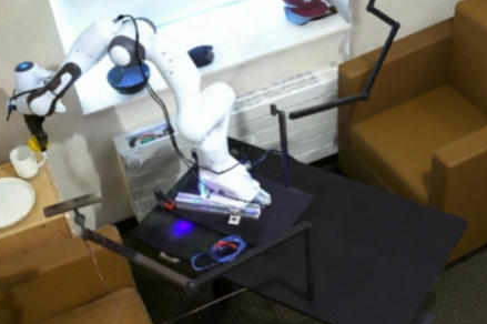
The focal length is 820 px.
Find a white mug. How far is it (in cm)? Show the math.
Location: (21, 162)
Edge pixels: (10, 156), (38, 167)
Size in the image = √((38 − 10)² + (167 − 156)²) = 30 px
Physical size ≈ 11.4 cm
Distance = focal length × physical size ÷ size in the image = 820 × 11.4 ÷ 30 = 311.6 cm
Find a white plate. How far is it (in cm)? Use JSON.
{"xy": [7, 193], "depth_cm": 312.8}
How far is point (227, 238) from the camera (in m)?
2.82
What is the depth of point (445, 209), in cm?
322.6
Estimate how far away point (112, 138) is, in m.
3.50
